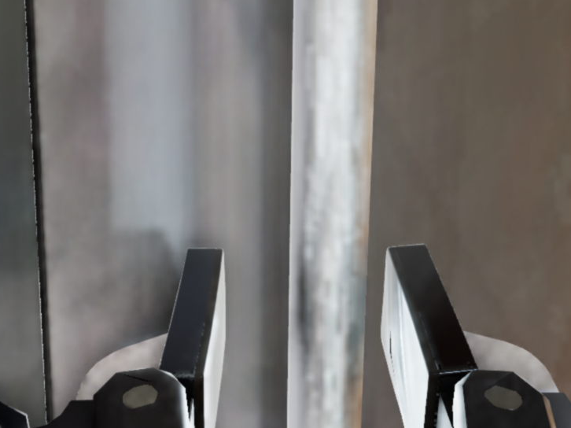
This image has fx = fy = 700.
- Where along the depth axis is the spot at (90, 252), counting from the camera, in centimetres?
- Looks like 12.1 cm.
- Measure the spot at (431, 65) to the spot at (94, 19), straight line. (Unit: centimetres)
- Roughly 9.8 cm.
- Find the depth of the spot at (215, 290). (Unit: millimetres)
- The camera is 115 mm from the spot at (215, 290).
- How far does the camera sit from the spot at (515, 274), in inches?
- The camera is 9.3 in from the spot at (515, 274).
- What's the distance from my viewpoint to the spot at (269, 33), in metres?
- The spot at (269, 33) sits about 0.141 m away.
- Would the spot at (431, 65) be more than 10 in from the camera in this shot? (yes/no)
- no
